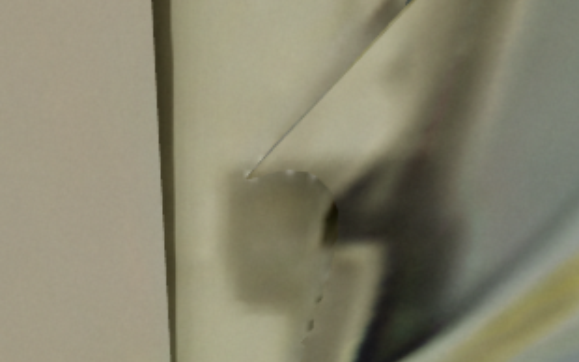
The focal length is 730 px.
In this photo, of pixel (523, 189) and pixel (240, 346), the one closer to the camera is pixel (523, 189).
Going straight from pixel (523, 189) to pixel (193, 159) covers 7 cm.
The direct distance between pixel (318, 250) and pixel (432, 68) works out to 5 cm.
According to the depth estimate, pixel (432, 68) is 14 cm from the camera.
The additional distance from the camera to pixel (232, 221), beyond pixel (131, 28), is 4 cm.
